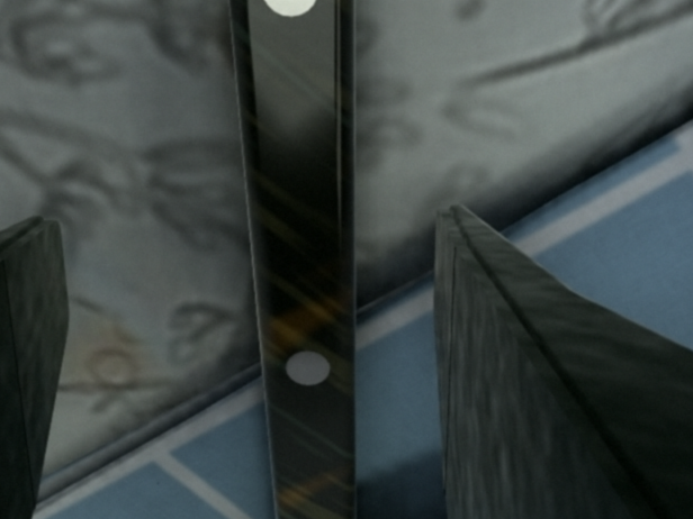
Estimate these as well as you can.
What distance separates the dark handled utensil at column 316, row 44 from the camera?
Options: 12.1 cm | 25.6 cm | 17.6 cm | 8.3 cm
8.3 cm
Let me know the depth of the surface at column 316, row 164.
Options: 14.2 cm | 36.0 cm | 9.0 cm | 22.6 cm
9.0 cm
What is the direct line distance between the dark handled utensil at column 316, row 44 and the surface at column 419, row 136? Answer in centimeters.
2.4 cm
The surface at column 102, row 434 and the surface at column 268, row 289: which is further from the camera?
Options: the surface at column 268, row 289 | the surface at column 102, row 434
the surface at column 102, row 434
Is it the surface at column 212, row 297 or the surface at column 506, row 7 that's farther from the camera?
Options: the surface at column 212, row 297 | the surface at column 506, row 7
the surface at column 212, row 297
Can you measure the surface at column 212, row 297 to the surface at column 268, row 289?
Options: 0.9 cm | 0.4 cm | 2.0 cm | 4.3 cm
2.0 cm
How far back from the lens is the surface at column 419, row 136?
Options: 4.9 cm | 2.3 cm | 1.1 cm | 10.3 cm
10.3 cm
